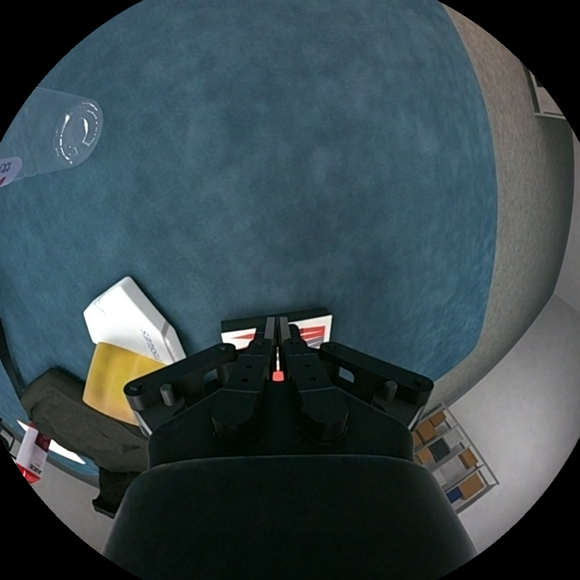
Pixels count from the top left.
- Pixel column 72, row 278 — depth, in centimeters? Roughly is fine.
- 14 centimeters
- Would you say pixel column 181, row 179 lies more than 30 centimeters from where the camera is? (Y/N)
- N
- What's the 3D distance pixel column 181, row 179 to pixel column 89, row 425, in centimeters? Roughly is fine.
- 35 centimeters
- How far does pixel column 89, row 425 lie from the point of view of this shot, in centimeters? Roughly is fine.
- 19 centimeters
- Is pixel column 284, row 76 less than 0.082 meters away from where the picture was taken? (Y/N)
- N
